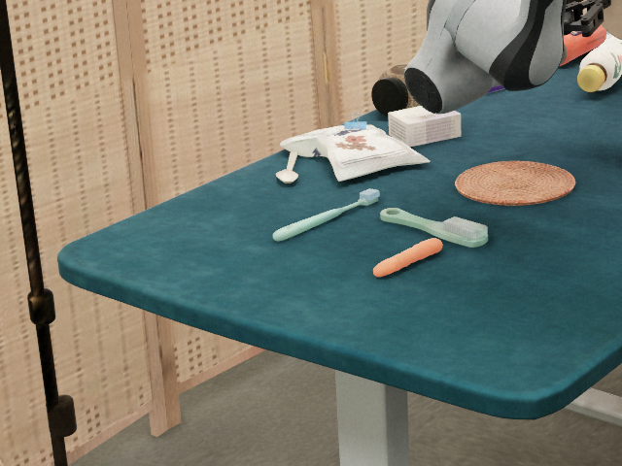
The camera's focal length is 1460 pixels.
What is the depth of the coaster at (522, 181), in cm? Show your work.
Physical size: about 16.2 cm
Edge pixels: (454, 183), (575, 183)
Size in the image = 575 - 454 = 121 px
Depth = focal length * physical size / size in the image = 1460 * 16.2 / 121 = 195.5 cm
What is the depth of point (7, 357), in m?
2.520
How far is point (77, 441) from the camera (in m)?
2.711
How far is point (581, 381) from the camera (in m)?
1.492
